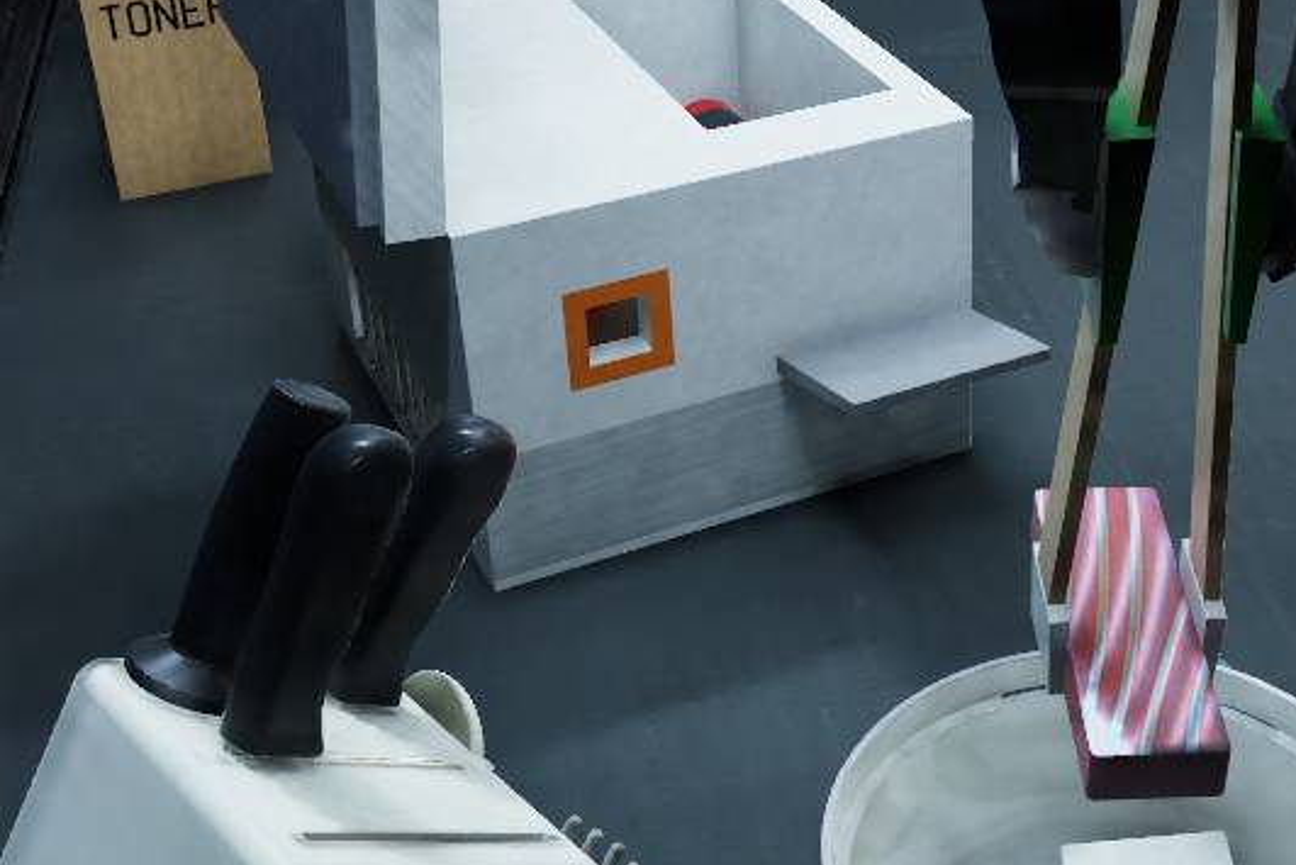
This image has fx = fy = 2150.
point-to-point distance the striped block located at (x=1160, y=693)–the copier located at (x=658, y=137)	25.5 centimetres
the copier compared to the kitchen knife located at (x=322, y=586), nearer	the kitchen knife
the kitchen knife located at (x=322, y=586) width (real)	1.6 centimetres
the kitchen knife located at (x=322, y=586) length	5.4 centimetres
